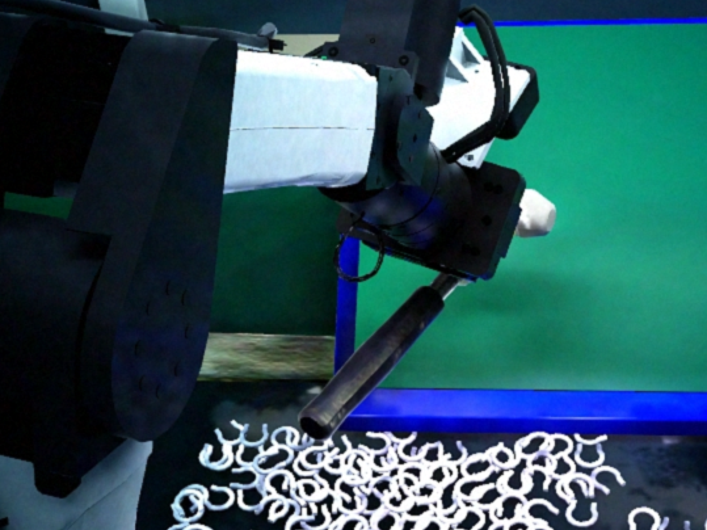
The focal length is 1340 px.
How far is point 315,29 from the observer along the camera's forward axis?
1294 millimetres

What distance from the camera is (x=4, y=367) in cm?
39.2

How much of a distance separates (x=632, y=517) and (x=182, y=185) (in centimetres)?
48.2

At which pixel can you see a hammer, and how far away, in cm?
[426,306], 81.6 cm

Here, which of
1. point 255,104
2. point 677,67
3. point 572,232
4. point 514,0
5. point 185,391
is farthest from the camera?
point 514,0

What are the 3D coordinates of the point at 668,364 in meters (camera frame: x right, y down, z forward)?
(0.207, 0.065, 0.872)

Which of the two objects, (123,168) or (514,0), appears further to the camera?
(514,0)

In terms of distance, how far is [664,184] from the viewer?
1026 mm

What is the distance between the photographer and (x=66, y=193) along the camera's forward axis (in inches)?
17.53

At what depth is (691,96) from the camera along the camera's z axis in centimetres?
111.9

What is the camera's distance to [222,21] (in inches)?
51.98

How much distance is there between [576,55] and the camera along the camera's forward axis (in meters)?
1.184

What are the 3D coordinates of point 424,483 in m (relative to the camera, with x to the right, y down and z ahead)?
(0.044, 0.135, 0.825)

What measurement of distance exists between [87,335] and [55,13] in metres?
0.115

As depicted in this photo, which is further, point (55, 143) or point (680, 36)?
point (680, 36)

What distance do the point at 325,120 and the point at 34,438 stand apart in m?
0.212

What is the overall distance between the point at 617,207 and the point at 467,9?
337 mm

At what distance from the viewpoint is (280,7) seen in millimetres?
1335
